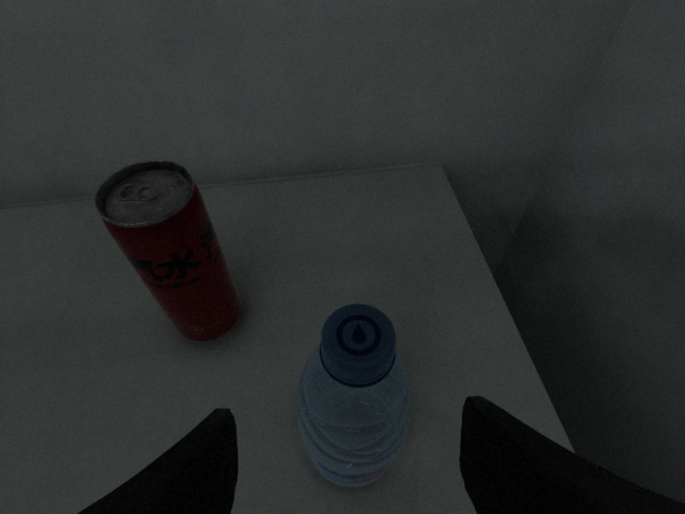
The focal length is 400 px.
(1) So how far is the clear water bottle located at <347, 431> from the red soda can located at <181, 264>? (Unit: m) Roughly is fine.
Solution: Approx. 0.14 meters.
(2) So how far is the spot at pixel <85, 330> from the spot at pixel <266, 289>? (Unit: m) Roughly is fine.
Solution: Approx. 0.16 meters.
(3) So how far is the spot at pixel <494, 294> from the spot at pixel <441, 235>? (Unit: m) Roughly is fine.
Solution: Approx. 0.08 meters.
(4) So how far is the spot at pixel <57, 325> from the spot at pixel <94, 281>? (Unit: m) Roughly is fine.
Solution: Approx. 0.05 meters.
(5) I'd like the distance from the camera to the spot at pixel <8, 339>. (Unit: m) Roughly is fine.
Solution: Approx. 0.34 meters.
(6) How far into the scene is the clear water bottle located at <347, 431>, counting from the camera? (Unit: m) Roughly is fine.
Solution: Approx. 0.18 meters.
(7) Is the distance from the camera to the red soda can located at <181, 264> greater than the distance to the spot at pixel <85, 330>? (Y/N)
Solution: N.
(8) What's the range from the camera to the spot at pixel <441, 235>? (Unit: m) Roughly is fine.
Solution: Approx. 0.41 meters.
